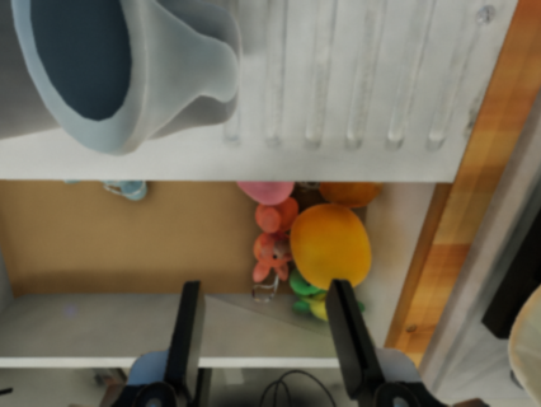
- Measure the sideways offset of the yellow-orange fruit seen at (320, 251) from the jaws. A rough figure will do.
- About 4cm right.
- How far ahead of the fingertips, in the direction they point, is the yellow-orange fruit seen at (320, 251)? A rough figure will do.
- About 5cm.
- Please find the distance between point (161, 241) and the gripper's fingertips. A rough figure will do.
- 16cm away.
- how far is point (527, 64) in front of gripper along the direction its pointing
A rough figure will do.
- Point (527, 64) is 5cm ahead.
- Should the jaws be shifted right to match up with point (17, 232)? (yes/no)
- No
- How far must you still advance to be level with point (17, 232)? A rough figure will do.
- Roughly 10cm ahead of the tips.
